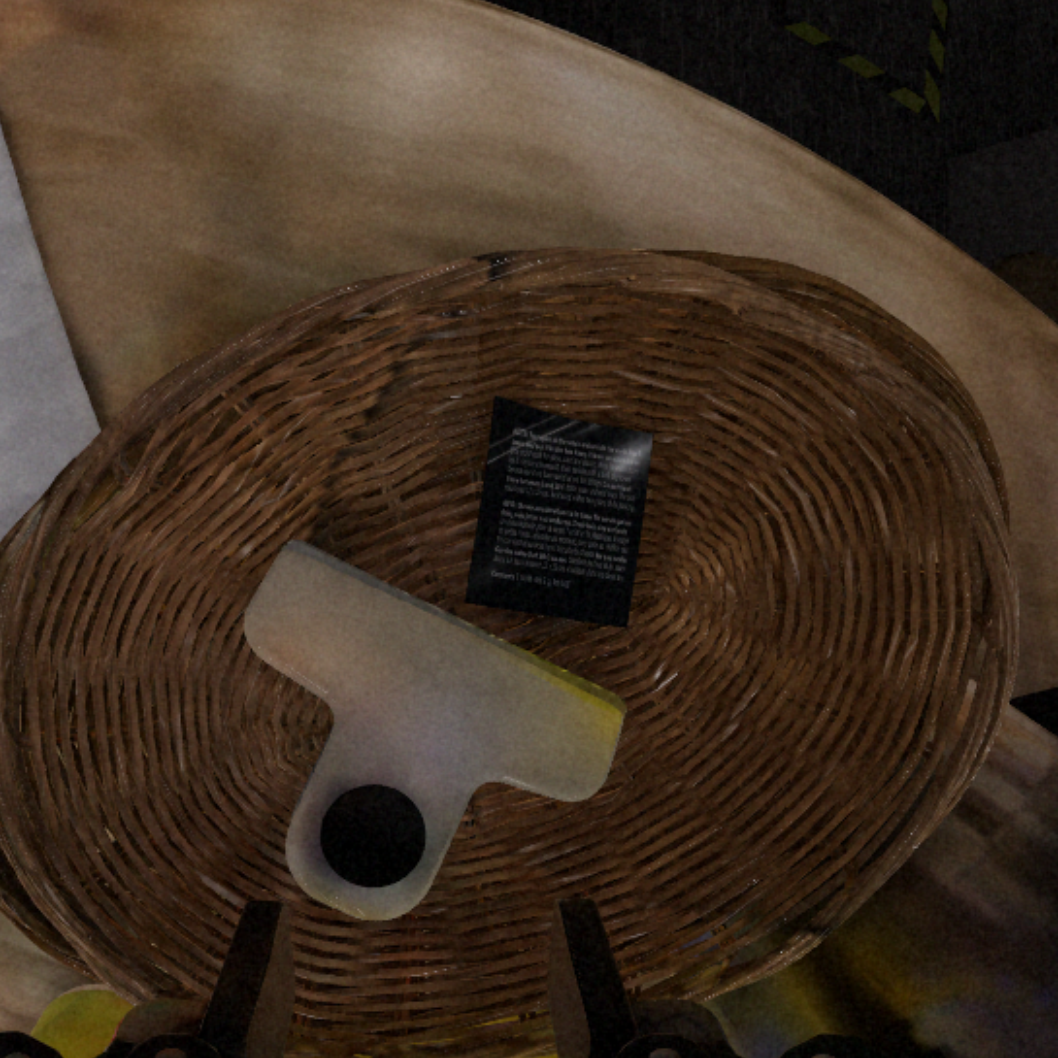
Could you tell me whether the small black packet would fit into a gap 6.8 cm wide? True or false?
true
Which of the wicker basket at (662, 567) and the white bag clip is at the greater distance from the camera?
the wicker basket
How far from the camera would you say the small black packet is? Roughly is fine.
17 cm
